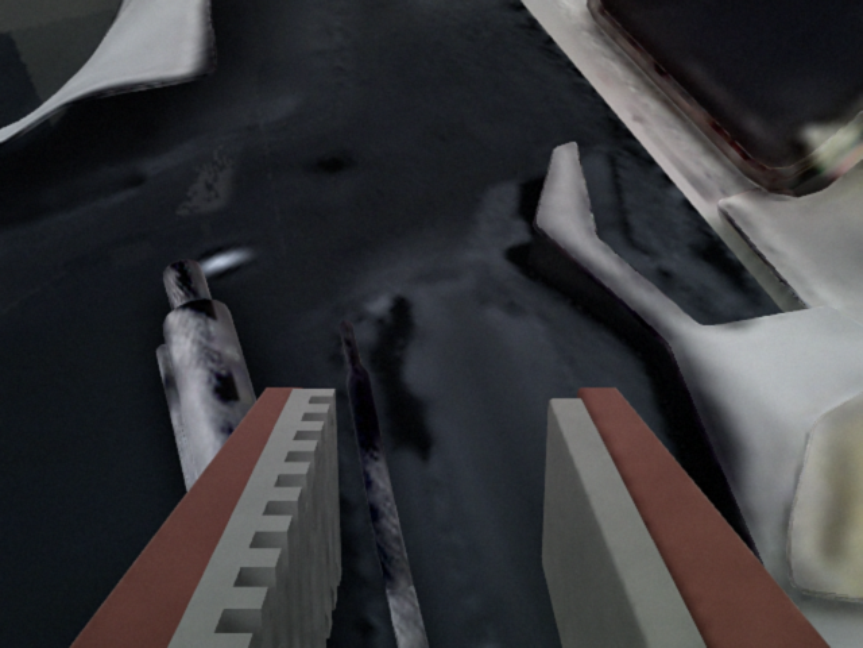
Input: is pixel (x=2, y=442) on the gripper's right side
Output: No.
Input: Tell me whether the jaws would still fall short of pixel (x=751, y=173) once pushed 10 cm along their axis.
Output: No.
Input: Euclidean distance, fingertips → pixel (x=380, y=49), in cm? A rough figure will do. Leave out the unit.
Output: 12
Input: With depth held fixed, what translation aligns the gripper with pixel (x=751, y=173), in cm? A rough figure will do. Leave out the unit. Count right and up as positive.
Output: 6, 2
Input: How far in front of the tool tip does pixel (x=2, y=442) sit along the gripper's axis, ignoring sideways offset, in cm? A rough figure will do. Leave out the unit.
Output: 3
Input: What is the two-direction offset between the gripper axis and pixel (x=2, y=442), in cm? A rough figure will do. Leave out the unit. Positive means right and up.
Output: -6, -1
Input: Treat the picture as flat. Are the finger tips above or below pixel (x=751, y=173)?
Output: Below.
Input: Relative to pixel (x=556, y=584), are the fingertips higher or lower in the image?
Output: Higher.
